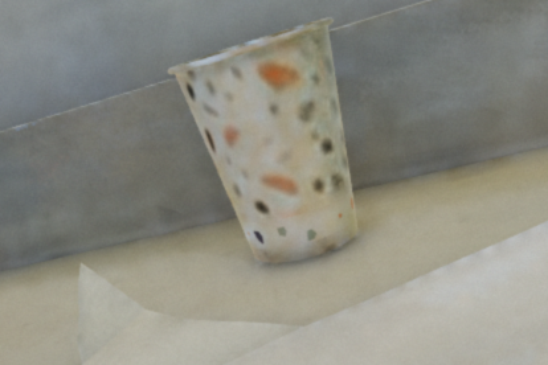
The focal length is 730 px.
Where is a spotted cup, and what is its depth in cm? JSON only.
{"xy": [266, 99], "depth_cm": 34.8}
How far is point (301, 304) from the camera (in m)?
0.32
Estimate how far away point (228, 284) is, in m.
0.37
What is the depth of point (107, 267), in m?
0.48
